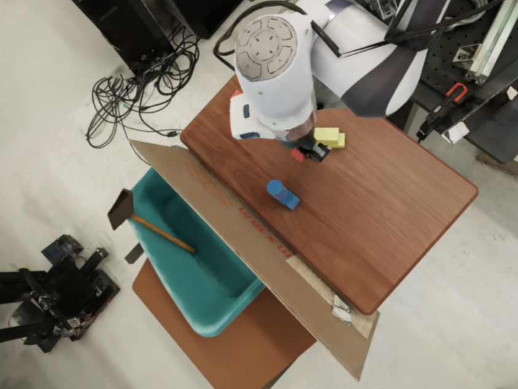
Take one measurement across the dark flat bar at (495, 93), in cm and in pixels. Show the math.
Real size ~ 6.0 cm
Edges: (487, 82), (504, 104)
Size in the image = sqrt((504 - 487)**2 + (104 - 82)**2) = 28 px
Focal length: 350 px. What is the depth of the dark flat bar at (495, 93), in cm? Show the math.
Depth = focal length * real size / size in the image = 350 * 6.0 / 28 = 75.0 cm
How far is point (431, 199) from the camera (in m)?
0.71
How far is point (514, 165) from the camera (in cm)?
131.7
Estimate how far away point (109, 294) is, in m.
1.55
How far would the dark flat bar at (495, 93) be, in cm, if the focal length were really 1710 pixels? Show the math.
Depth = focal length * real size / size in the image = 1710 * 6.0 / 28 = 366.4 cm
